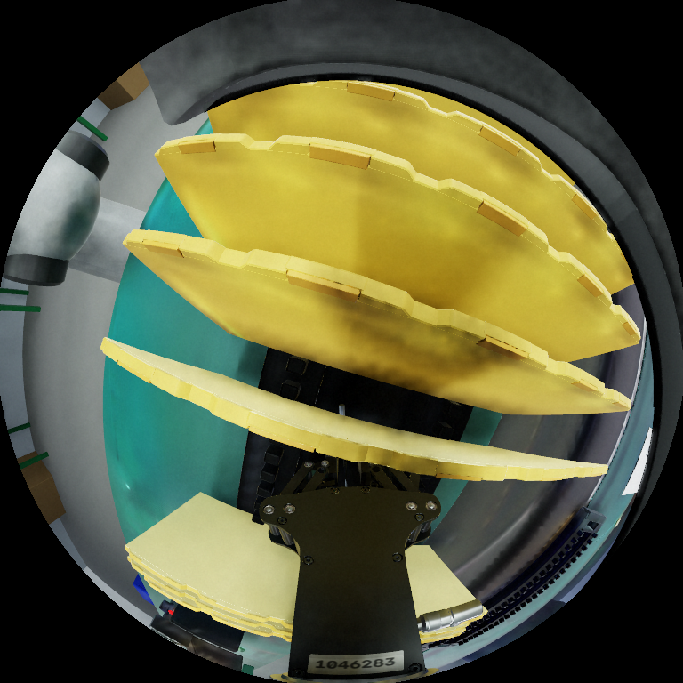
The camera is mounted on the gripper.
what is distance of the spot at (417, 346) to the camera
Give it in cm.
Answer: 6.3 centimetres.
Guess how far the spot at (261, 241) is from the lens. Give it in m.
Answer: 0.090 metres.
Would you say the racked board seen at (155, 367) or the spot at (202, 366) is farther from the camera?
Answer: The spot at (202, 366).
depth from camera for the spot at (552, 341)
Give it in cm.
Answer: 8.8 centimetres.
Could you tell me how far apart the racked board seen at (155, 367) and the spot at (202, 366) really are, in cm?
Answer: 14.6 centimetres.
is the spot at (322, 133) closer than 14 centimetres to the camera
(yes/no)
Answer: Yes.
